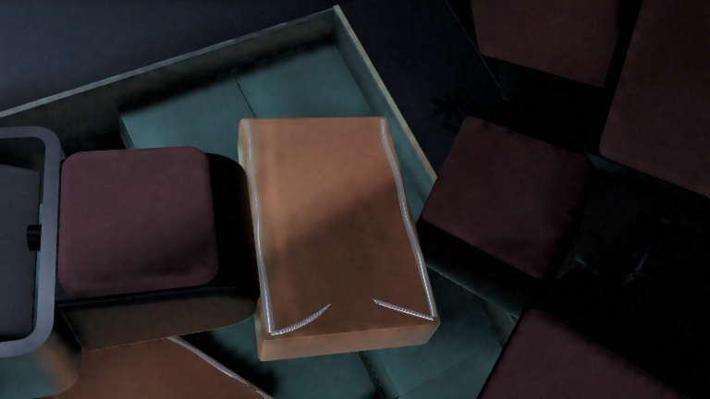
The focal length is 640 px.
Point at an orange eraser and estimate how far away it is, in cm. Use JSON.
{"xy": [317, 297], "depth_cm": 9.6}
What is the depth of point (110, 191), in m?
0.089
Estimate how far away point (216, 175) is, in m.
0.098
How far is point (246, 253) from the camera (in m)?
0.095
